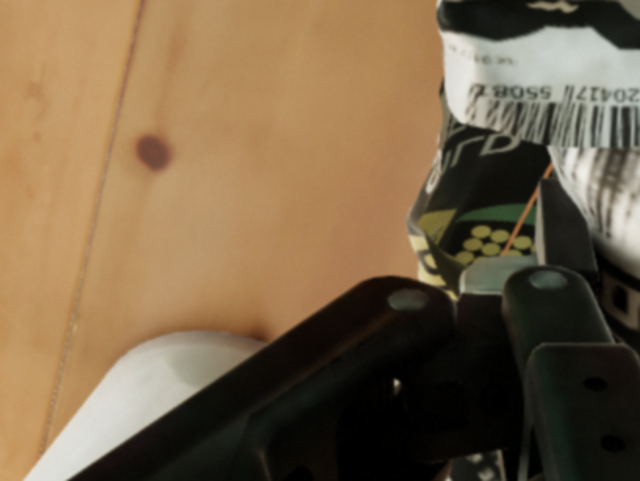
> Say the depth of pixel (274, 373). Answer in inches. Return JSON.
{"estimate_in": 4.3}
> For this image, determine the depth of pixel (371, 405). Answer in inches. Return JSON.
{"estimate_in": 5.3}
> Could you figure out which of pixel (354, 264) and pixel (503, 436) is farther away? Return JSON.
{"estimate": "pixel (354, 264)"}
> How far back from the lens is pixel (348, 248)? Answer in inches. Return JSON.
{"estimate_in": 20.6}
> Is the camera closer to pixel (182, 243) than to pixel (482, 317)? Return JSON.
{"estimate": false}
